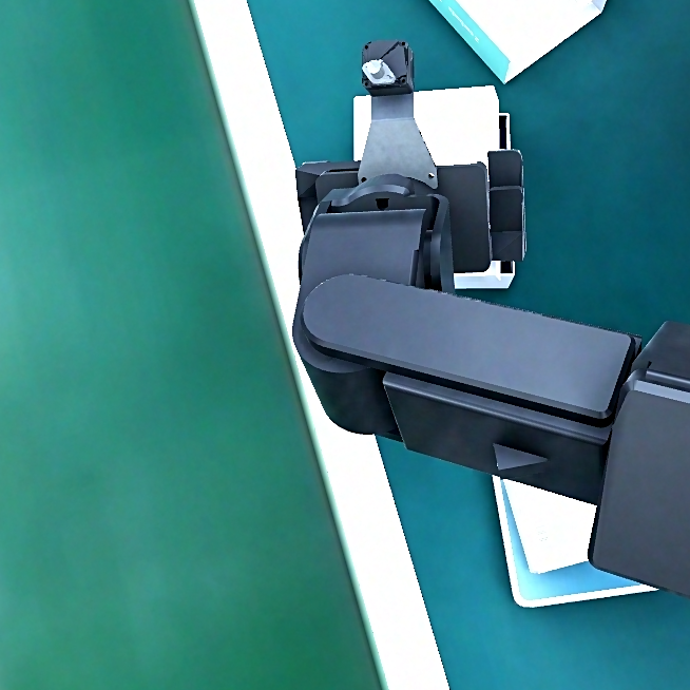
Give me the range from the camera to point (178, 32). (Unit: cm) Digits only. 76.2
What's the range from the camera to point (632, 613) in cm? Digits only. 65.3
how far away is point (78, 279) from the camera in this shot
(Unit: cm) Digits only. 72.0
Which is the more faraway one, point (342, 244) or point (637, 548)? point (342, 244)
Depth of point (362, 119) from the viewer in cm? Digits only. 66.5
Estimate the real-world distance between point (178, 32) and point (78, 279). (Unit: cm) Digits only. 21.3
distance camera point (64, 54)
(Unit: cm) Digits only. 76.1
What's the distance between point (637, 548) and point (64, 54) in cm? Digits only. 59.7
